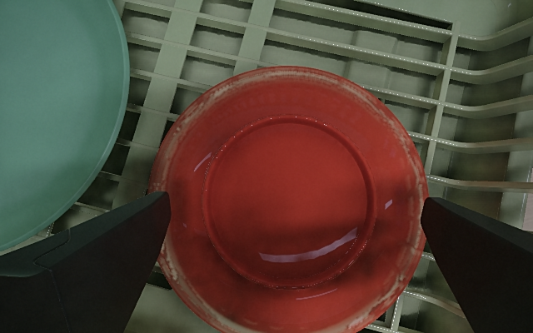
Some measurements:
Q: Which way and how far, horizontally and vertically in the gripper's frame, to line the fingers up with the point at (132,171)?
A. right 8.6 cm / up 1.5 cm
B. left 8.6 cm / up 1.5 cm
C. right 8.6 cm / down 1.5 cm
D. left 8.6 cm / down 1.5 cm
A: D
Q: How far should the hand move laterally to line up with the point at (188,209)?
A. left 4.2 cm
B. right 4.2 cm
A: A
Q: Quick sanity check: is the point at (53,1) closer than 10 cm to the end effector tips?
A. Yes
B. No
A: B
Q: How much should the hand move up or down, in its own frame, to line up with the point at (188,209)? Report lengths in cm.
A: Down 1.1 cm
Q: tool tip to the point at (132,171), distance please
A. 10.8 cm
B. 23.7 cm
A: A
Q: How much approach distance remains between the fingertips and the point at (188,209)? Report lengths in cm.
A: 1.6 cm
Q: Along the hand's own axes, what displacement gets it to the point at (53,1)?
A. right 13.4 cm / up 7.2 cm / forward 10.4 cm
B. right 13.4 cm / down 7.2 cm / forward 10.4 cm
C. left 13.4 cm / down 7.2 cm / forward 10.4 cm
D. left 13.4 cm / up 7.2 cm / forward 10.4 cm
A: D
